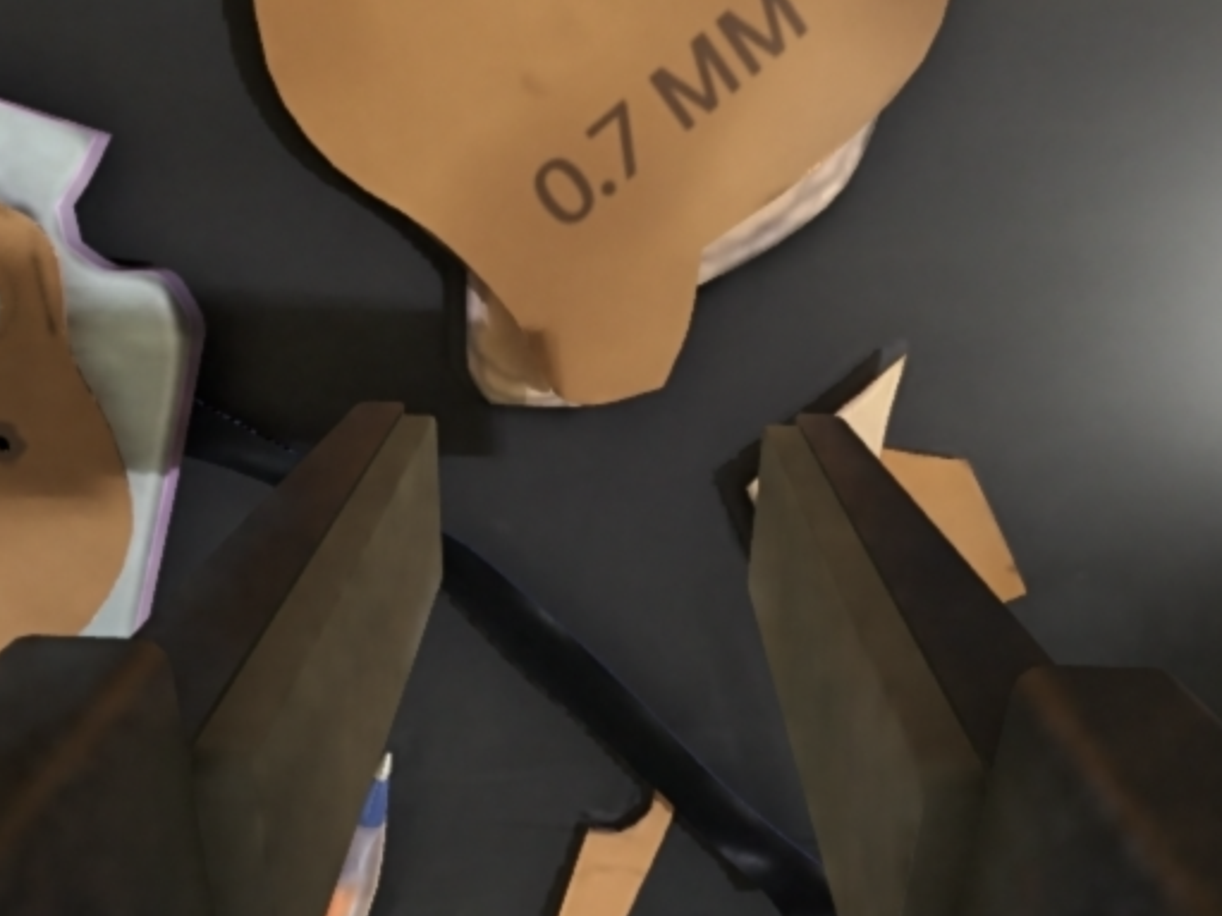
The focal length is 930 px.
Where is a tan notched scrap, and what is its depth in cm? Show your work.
Position in the image: (611, 862)
Opposite edges: (579, 852), (642, 881)
Size in the image = √((642 - 579)² + (881 - 852)²) = 69 px
Actual size ≈ 1.1 cm
Depth = focal length · actual size / size in the image = 930 · 1.1 / 69 = 14.8 cm
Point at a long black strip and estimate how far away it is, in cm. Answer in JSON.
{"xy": [780, 859], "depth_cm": 13.4}
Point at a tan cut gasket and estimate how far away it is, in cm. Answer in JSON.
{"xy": [15, 568], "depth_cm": 11.6}
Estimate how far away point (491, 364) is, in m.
0.114
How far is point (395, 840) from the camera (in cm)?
14.0
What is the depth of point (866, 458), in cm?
7.7
